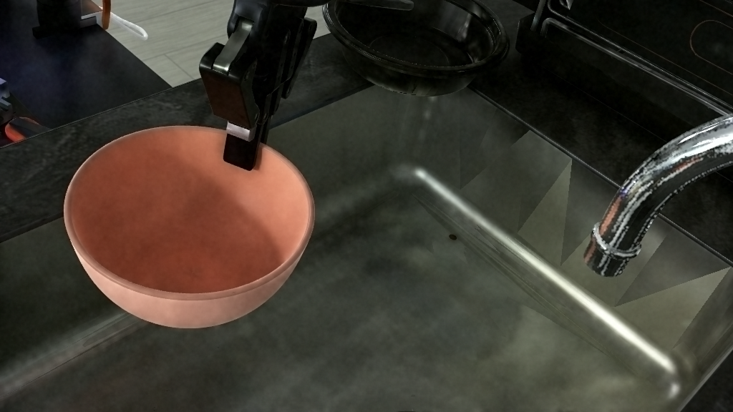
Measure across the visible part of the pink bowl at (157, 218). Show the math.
Real size ≈ 14.7 cm
Edge pixels: (69, 185), (297, 263)
Apparent size = √((297 - 69)² + (263 - 185)²) = 241 px
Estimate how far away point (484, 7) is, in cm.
79.1
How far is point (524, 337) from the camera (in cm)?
73.3
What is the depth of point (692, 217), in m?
0.67
